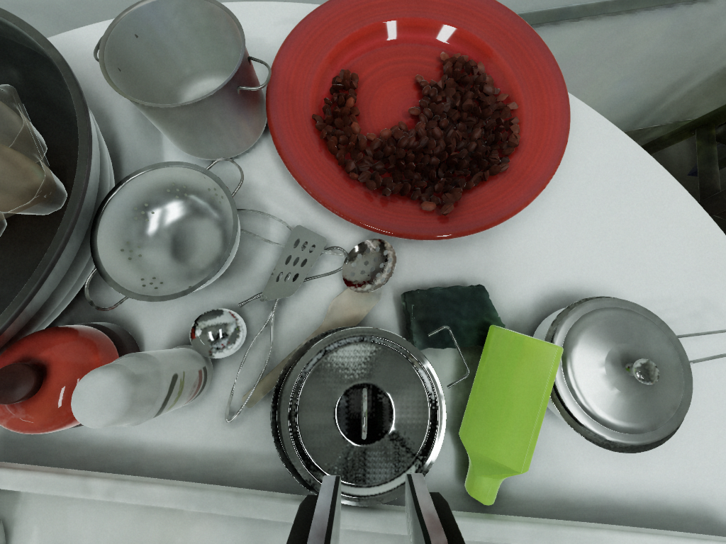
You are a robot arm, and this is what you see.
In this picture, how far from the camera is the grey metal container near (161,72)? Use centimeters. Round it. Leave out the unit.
23

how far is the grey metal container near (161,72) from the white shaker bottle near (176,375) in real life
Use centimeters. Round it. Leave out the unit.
24

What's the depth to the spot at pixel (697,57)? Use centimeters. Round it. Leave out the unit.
71

